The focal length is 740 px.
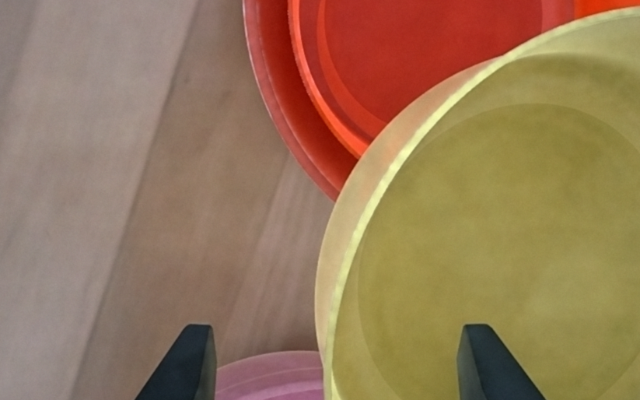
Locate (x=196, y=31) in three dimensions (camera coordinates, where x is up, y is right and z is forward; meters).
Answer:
(0.058, -0.042, 0.252)

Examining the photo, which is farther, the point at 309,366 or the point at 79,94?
the point at 79,94

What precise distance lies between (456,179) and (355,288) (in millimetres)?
33

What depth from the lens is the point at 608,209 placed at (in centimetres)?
17.6

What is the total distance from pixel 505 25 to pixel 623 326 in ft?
0.409

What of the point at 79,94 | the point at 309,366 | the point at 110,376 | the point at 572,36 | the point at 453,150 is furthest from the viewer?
the point at 110,376

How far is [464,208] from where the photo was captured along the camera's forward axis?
0.545ft

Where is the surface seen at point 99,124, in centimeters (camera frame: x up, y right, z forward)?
(2.6, -7.5, 25.0)

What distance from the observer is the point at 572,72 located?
0.536ft

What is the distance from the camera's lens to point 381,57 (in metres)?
0.258

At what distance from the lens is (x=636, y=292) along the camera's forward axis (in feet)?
0.599

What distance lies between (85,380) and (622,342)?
0.599ft

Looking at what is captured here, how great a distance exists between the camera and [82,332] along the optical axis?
26.3cm

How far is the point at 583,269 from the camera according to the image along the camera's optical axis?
17.7cm

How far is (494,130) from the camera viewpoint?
0.541 feet

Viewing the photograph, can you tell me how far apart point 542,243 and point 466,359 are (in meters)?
0.066

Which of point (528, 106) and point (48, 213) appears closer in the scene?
point (528, 106)

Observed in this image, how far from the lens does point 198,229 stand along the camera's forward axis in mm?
266

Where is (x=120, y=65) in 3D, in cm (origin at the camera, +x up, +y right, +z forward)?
(4.5, -6.7, 24.8)

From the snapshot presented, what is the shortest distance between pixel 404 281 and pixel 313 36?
115 mm

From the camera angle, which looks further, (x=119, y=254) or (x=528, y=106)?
(x=119, y=254)

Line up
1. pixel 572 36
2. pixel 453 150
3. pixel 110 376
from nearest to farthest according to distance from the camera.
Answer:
pixel 572 36 < pixel 453 150 < pixel 110 376

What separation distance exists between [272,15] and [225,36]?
28 mm
